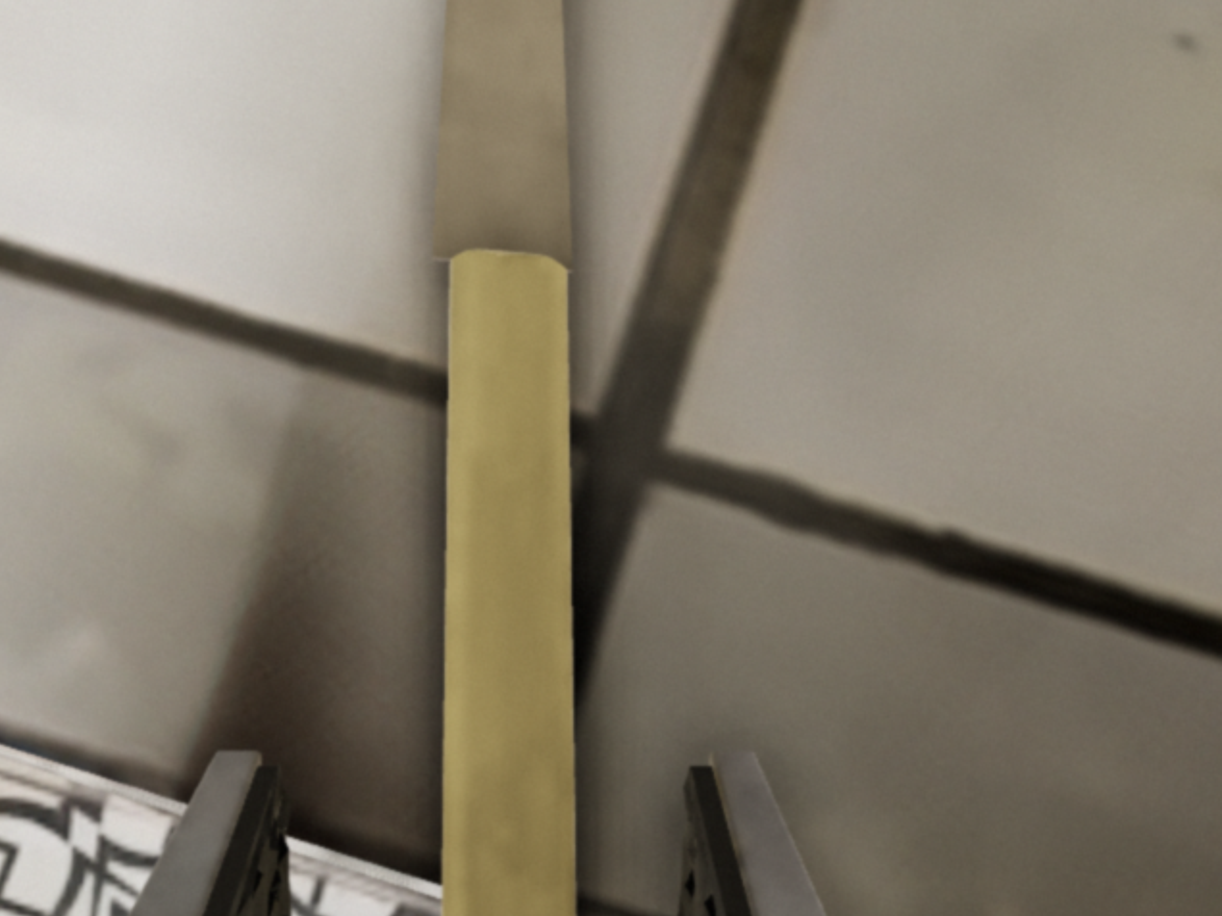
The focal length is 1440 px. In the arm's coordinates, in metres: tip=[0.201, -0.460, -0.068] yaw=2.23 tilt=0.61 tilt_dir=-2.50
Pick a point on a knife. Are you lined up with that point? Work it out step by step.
Knife: at (530, 749)
Going straight down, the gripper lands at: (487, 872)
Error right in the image ≈ 0.004 m
Error up in the image ≈ 0.012 m
Image right, in the arm's axes = (cos(yaw), sin(yaw)) = (cos(2.23), sin(2.23)) = (-0.612, 0.790)
Image up, in the arm's axes = (-sin(yaw), cos(yaw)) = (-0.790, -0.612)
Move = error right · image right + error up · image up = 0.004 · (-0.612, 0.790) + 0.012 · (-0.790, -0.612) = (-0.012, -0.004) m
Target = tip + move = (0.201, -0.460) + (-0.012, -0.004) = (0.189, -0.464) m
Distance to move = √((-0.012)² + (-0.004)²) = 0.013 m
Lined up (within 0.02 m)? 0.013 < 0.02, so yes
